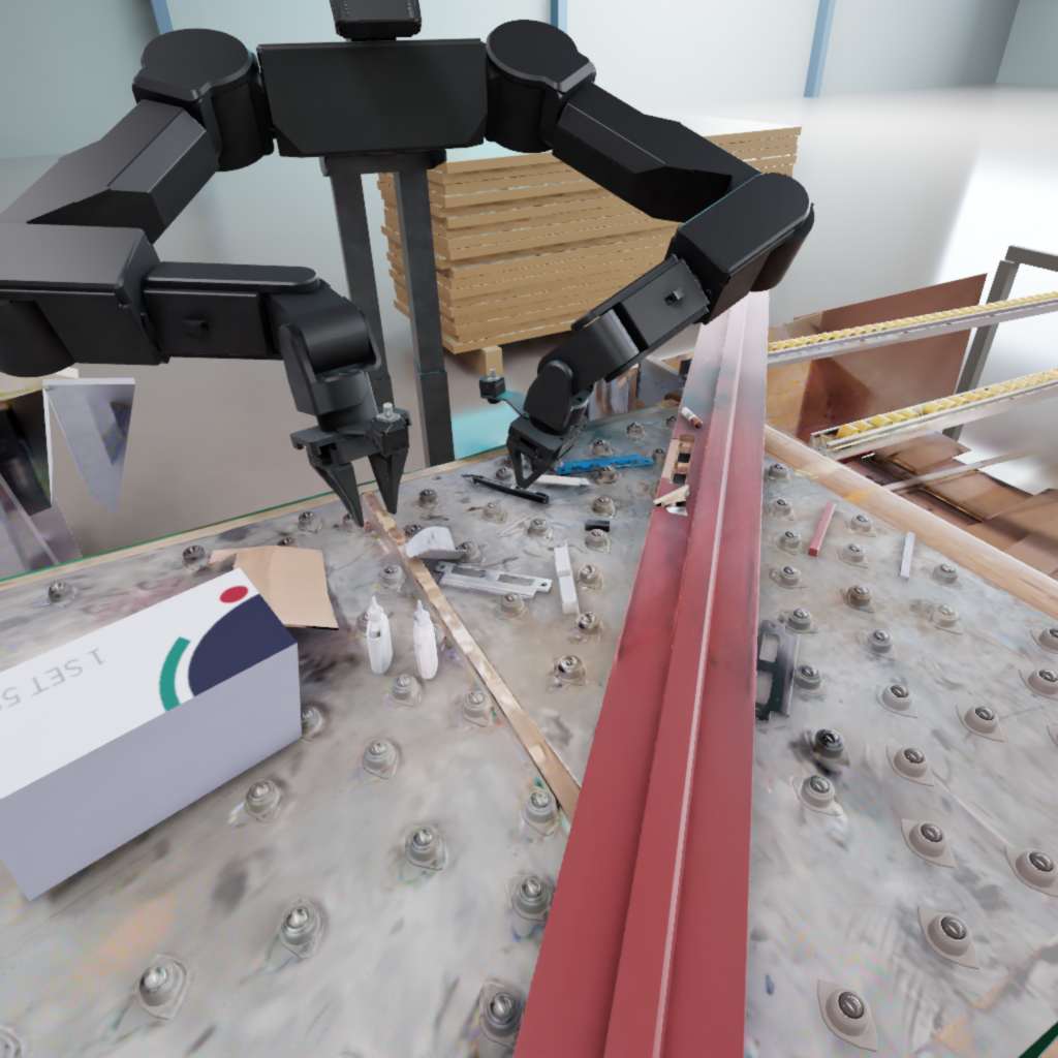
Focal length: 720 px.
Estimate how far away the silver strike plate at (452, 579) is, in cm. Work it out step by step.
Actual size ≈ 14.1 cm
Edges: (433, 571), (547, 591)
Size in pixels = √((547 - 433)² + (591 - 571)²) = 116 px
Distance = focal length × actual size / size in pixels = 720 × 14.1 / 116 = 87.5 cm
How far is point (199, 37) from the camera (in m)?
0.83
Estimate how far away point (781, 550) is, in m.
0.89
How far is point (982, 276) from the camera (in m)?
2.20
